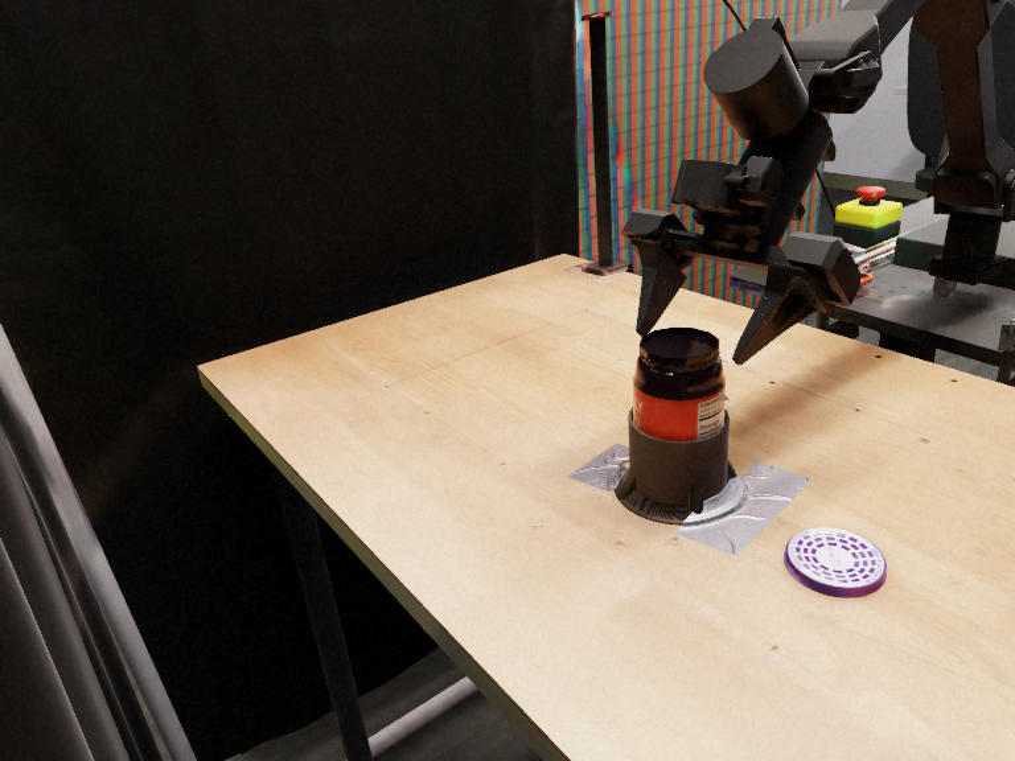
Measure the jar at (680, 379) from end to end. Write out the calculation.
Actual span ≈ 9.2 cm
Edge pixels: (680, 327), (680, 440)
Span in pixels = 440 − 327 = 113 px
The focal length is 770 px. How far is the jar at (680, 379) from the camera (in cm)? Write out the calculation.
Distance = focal length × actual span ÷ span in pixels = 770 × 9.2 ÷ 113 = 62.7 cm
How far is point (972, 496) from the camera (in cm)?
60.3
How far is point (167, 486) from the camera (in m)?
1.04
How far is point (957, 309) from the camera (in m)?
0.97
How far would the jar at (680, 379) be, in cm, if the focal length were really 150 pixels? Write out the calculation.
Distance = focal length × actual span ÷ span in pixels = 150 × 9.2 ÷ 113 = 12.2 cm
